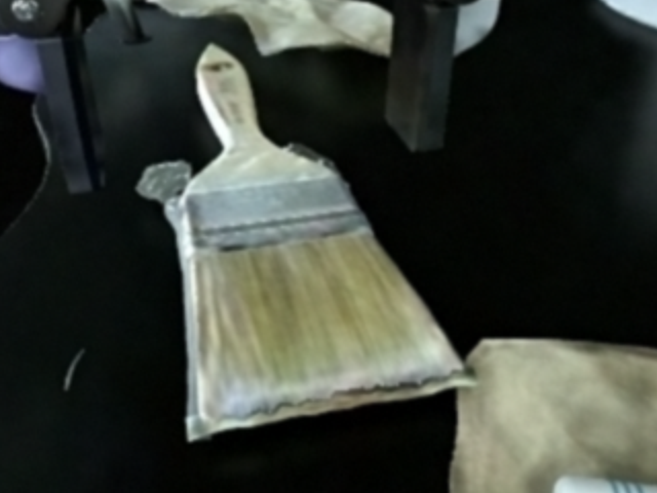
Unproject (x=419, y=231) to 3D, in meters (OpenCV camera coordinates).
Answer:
(0.028, -0.005, 0.201)

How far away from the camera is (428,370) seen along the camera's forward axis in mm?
145

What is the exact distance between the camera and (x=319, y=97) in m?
0.277

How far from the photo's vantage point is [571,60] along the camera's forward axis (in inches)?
12.42

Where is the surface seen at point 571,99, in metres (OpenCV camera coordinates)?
(0.104, -0.064, 0.279)

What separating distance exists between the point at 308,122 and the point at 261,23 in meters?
0.069

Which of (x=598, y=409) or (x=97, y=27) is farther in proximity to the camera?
(x=97, y=27)

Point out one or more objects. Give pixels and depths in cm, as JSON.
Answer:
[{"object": "beige napkin", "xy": [278, 23], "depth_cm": 29.5}, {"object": "paint brush", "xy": [282, 214], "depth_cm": 18.1}]

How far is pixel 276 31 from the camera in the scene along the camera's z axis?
0.942 ft

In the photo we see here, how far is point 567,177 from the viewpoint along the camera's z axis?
22.8cm

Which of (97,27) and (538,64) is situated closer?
(538,64)

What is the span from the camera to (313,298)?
156 mm

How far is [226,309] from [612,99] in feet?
0.685

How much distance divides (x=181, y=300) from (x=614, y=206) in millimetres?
141

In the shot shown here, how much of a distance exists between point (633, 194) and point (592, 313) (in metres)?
0.067

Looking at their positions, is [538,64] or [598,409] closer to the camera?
[598,409]

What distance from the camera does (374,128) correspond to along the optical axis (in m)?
0.255

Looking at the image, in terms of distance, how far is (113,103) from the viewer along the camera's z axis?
268mm
